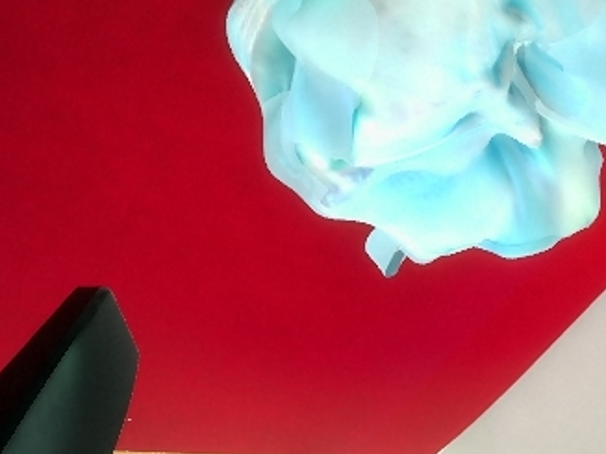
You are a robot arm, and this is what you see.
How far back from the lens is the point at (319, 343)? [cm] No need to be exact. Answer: 43cm
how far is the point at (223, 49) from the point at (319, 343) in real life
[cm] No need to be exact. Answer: 22cm
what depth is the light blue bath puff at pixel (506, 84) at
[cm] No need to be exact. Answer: 16cm
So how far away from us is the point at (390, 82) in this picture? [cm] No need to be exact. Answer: 15cm
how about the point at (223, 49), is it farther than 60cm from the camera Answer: no
